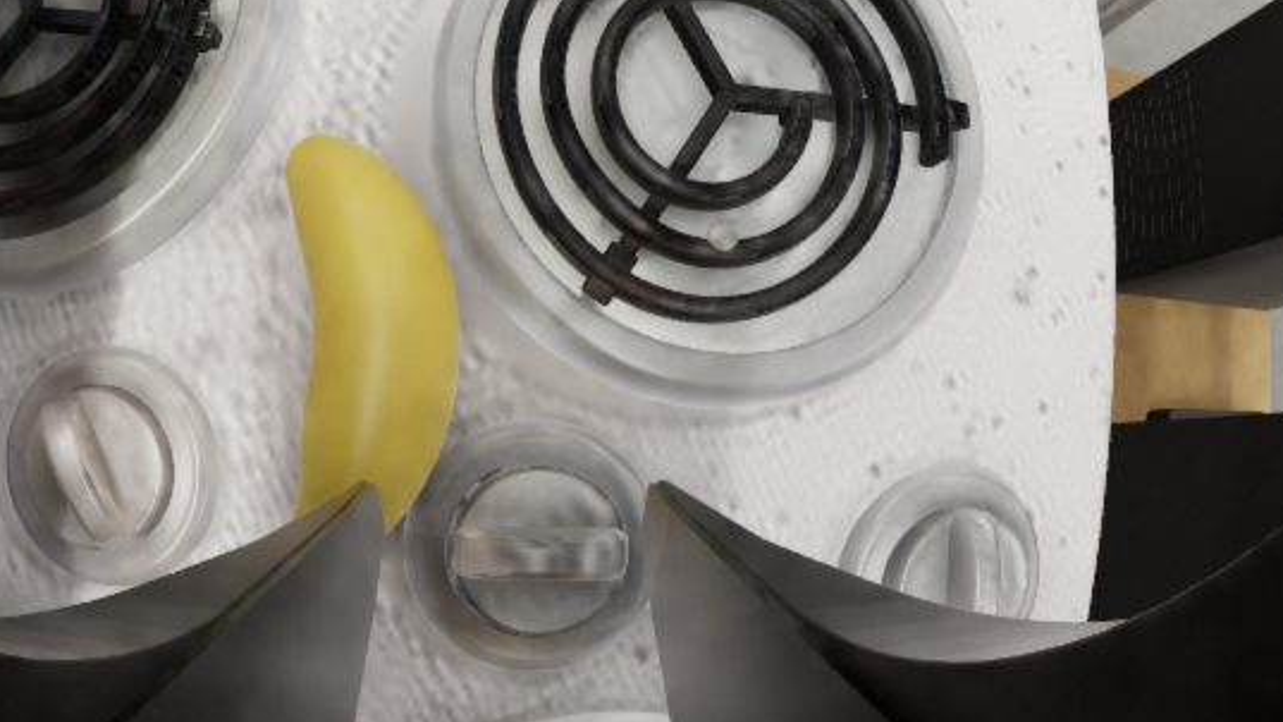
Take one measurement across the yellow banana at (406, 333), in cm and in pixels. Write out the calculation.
True size ~ 2.8 cm
Endpoints: (313, 335), (460, 332)
Apparent size = sqrt((460 - 313)**2 + (335 - 332)**2) = 147 px
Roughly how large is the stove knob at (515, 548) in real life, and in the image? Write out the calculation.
True size ~ 3.4 cm
Endpoints: (452, 548), (628, 548)
Apparent size = 628 - 452 = 176 px
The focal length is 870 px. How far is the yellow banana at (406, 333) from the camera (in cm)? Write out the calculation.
Depth = focal length * true size / apparent size = 870 * 2.8 / 147 = 16.6 cm
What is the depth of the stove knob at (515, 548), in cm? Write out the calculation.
Depth = focal length * true size / apparent size = 870 * 3.4 / 176 = 16.8 cm
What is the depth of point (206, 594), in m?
0.067
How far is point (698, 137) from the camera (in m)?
0.178
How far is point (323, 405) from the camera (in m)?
0.152
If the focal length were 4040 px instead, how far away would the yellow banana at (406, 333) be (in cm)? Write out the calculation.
Depth = focal length * true size / apparent size = 4040 * 2.8 / 147 = 77.0 cm
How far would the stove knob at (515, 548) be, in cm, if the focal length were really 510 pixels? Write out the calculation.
Depth = focal length * true size / apparent size = 510 * 3.4 / 176 = 9.9 cm
